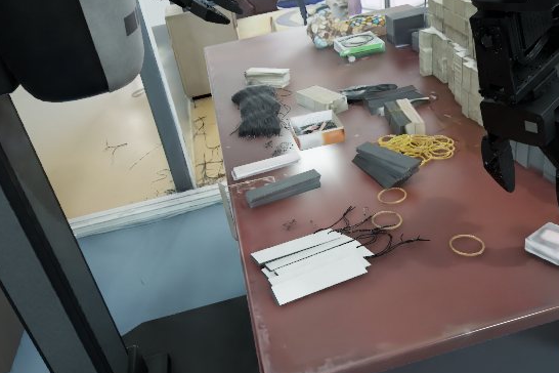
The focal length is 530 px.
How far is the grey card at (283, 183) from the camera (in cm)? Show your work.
Physical size ≈ 12.8 cm
Endpoints: (249, 195), (317, 172)
Size in pixels = √((317 − 249)² + (195 − 172)²) = 72 px
Distance from the camera = focal length × physical size / size in pixels = 530 × 12.8 / 72 = 94.2 cm
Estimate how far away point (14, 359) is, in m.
1.774
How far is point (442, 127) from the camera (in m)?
1.047
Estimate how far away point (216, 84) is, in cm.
151.0
